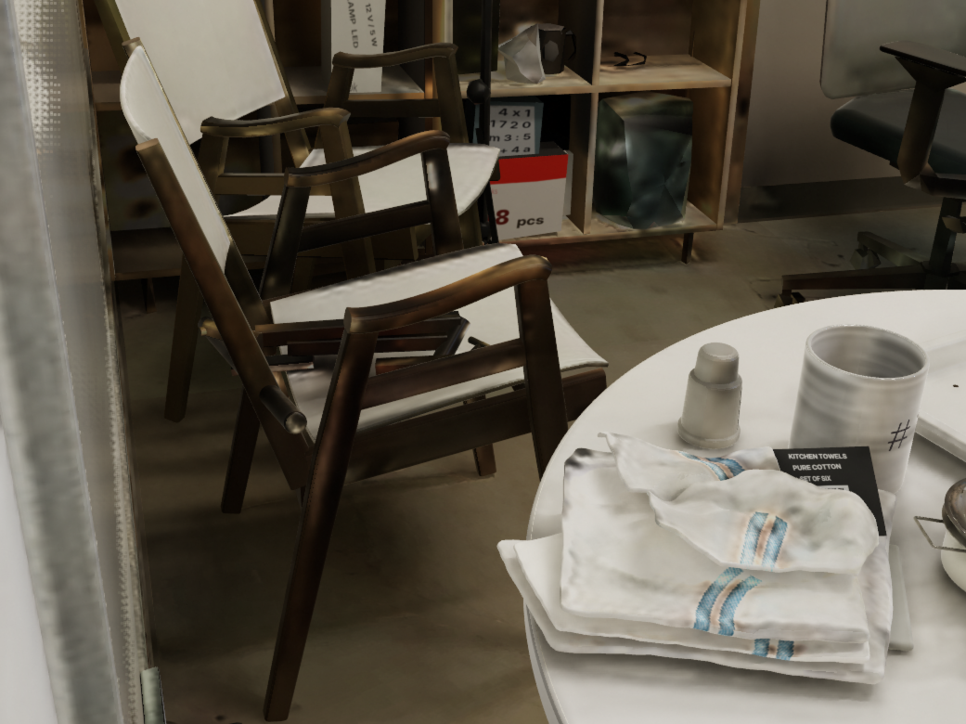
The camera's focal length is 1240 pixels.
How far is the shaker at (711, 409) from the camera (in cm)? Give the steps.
Physical size: about 4.0 cm
Opposite edges: (684, 405), (739, 413)
Apparent size = sqrt((739 - 684)^2 + (413 - 405)^2) = 56 px
Depth = focal length * physical size / apparent size = 1240 * 4.0 / 56 = 88.6 cm
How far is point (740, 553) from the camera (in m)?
0.680
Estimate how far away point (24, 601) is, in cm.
33.3
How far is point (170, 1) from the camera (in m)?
2.179
